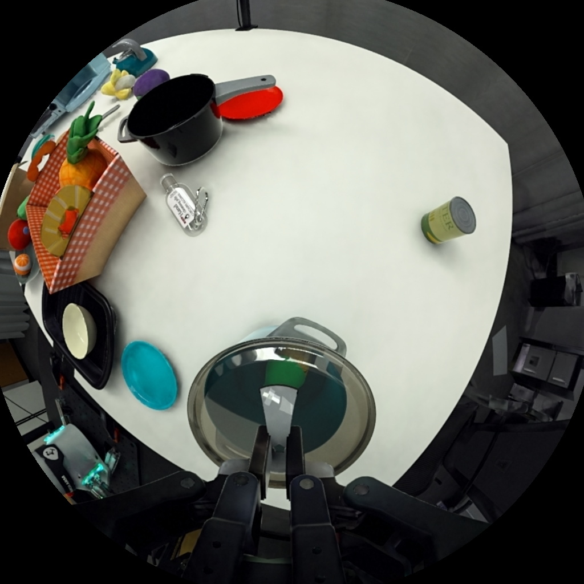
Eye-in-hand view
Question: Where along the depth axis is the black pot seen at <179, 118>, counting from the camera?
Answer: 21.2 centimetres

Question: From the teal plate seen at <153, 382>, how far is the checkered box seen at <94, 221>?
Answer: 21.6 centimetres

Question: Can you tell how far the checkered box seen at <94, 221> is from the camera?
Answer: 15.5 centimetres

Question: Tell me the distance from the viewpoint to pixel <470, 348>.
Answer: 22.5 centimetres

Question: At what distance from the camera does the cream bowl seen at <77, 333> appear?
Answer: 20.9 centimetres

